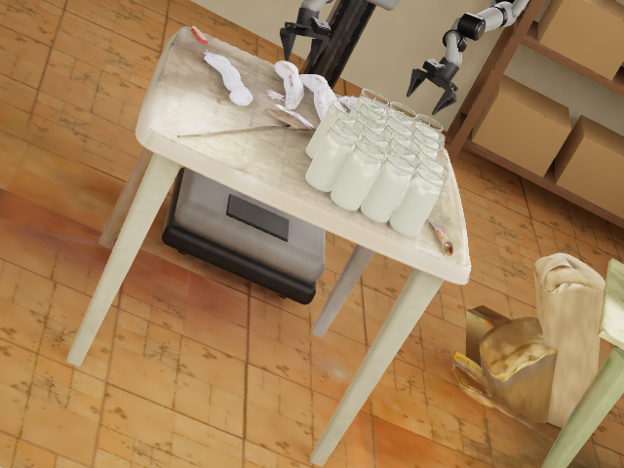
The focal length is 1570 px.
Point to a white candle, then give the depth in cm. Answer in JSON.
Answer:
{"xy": [421, 188], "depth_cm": 370.4}

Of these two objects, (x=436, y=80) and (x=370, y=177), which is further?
(x=436, y=80)

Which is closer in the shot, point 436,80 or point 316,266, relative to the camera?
point 436,80

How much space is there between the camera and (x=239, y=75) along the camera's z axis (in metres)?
4.116

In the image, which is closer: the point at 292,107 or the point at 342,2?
the point at 292,107

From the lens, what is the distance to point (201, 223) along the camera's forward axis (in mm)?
4575

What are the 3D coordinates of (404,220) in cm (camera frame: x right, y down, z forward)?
(21.9, -3.1, 373.9)

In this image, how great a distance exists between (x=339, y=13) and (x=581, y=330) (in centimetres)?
119.0

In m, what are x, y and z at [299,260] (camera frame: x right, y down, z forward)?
(-0.036, 0.079, 4.626)

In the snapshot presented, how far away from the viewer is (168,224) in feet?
15.095

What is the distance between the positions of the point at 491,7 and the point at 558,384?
1.190m

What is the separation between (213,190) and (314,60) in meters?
0.671

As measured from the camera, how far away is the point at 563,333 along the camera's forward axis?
15.491ft

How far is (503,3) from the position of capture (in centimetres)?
446.0

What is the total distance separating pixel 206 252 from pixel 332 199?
0.956m

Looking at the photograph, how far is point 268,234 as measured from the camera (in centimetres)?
462.6

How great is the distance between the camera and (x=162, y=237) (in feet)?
15.096

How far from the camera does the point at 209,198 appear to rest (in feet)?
15.256
